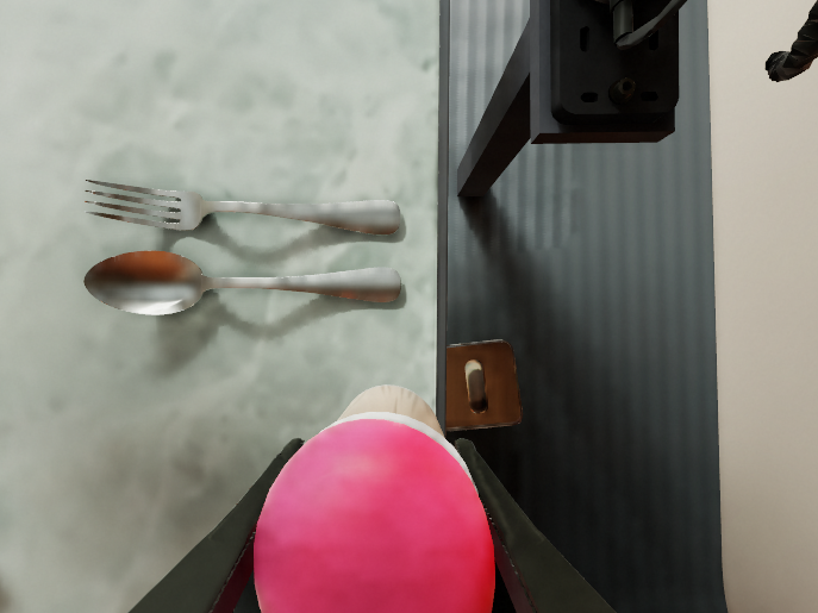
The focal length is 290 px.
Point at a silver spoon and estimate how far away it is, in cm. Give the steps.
Pixel: (127, 282)
Edge pixels: (83, 282), (400, 282)
Apparent size = 400 - 83 = 317 px
True size ~ 19.0 cm
Distance = focal length * true size / apparent size = 290 * 19.0 / 317 = 17.4 cm
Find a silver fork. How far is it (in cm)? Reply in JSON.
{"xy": [373, 212], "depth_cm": 18.8}
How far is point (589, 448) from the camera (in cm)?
50.1
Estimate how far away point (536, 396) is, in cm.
50.1
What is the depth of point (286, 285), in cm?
18.3
